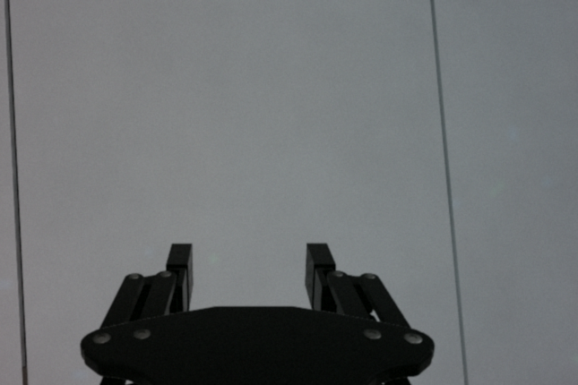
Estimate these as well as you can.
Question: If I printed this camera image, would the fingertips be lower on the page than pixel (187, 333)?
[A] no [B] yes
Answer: A

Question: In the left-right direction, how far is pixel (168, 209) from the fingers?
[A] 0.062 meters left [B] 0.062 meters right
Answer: A

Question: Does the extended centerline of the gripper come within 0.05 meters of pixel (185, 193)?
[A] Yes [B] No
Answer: B

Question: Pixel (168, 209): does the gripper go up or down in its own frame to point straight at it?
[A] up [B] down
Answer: B

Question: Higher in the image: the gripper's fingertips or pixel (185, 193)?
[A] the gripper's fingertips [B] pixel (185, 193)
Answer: B

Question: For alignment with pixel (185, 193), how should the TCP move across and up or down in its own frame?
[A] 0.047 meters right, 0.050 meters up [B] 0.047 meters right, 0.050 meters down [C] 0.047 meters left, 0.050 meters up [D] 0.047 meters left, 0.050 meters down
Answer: D

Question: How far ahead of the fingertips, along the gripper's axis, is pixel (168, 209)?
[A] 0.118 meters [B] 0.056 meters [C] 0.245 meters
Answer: C

